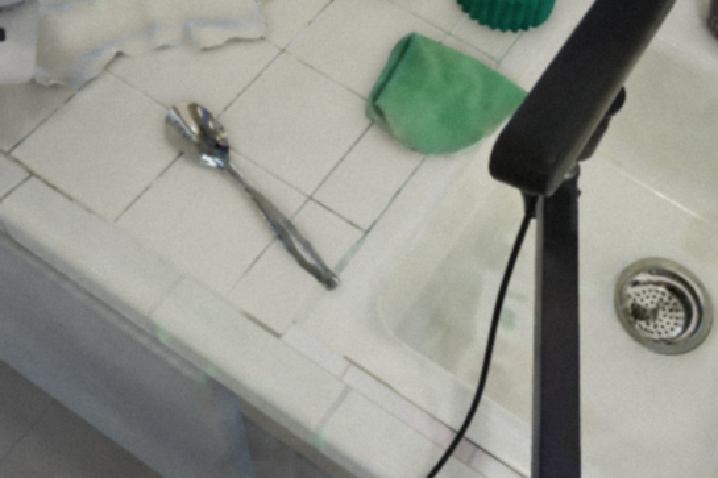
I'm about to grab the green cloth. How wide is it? about 113 mm
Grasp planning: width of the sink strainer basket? about 90 mm
